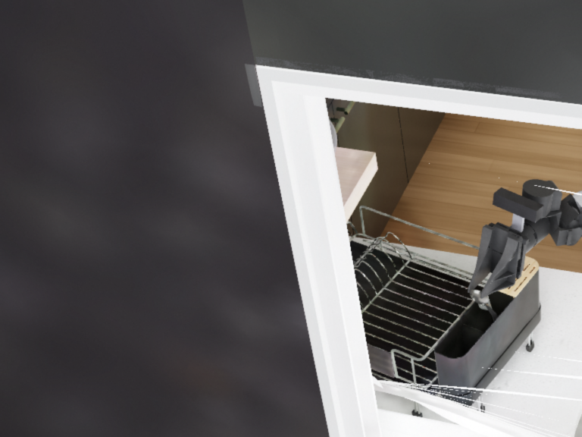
range to point 267,26 (metres) = 2.3
foreground pick, point 256,334 vs point 446,287 = point 256,334
point 327,435 camera depth (metres) = 2.8
